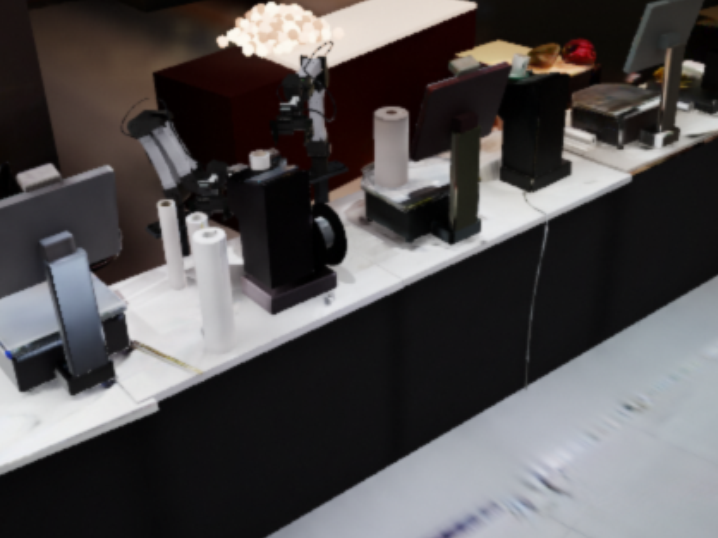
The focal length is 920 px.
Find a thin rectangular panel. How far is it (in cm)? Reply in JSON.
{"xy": [26, 232], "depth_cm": 223.9}
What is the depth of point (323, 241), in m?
2.74
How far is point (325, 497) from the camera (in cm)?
317.9
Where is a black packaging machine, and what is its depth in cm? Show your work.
Location: (280, 229)
Edge pixels: (273, 147), (301, 302)
Size in pixels = √((301 − 273)² + (302 − 147)²) = 158 px
Actual size ≈ 48.5 cm
Distance = focal length × actual size / size in pixels = 920 × 48.5 / 158 = 282.4 cm
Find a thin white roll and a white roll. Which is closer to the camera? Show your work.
Thin white roll: pixel (176, 272), depth ≈ 288.7 cm
White roll: pixel (205, 246), depth ≈ 244.5 cm
Compare the depths: 244.5 < 288.7
Closer: white roll
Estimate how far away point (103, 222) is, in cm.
237.8
